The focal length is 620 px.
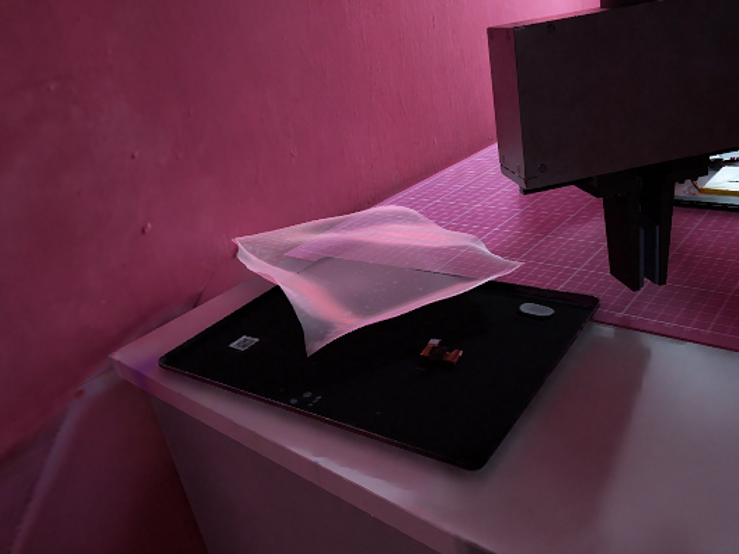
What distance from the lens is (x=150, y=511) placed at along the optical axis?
1.712 ft

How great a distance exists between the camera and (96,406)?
47.3 centimetres

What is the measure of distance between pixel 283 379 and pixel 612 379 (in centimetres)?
19.0

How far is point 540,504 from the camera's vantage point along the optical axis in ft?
0.858

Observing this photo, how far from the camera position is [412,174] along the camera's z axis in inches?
28.35

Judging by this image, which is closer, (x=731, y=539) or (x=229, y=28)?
(x=731, y=539)

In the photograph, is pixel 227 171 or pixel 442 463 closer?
pixel 442 463

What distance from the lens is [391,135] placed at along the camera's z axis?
68.2 centimetres

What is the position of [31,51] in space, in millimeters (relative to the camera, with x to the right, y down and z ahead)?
(-215, -144, 406)

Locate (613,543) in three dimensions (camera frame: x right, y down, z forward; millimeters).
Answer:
(95, 104, 238)

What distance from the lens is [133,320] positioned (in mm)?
486

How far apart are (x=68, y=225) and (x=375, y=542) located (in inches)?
11.64

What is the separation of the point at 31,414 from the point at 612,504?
0.382 meters

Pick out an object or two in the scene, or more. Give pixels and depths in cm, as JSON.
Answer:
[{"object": "translucent plastic bag", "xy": [404, 275], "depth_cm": 41.7}]

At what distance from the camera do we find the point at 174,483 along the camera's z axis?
1.756 feet

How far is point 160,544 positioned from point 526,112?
460 millimetres

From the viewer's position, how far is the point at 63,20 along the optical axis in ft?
1.368

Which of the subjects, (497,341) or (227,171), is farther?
(227,171)
